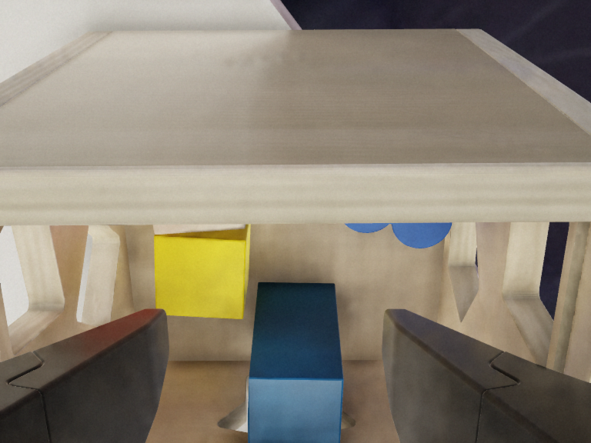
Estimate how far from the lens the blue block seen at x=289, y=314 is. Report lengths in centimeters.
Approximately 24.8cm.
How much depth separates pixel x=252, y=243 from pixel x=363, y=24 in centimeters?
Approximately 71.0cm.
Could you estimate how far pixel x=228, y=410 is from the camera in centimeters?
Estimated at 25.7cm.
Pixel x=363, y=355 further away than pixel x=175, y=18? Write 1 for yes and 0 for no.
1
